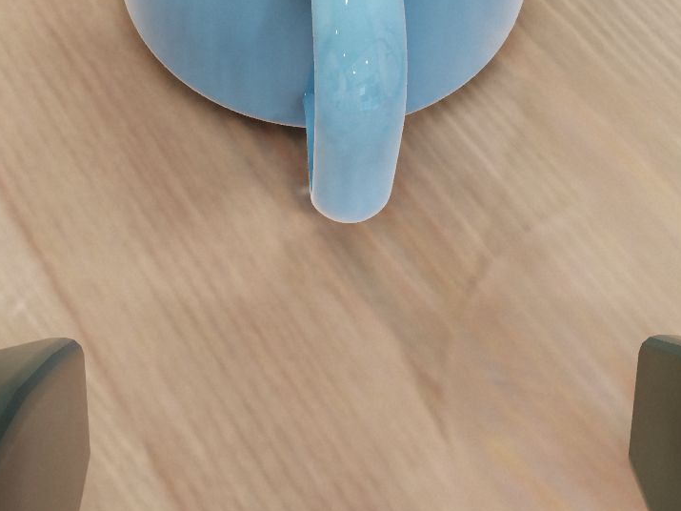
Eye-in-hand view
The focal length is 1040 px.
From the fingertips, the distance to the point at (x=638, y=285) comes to 4.4 inches.
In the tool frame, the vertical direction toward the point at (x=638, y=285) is down.
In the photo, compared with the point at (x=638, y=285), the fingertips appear lower.
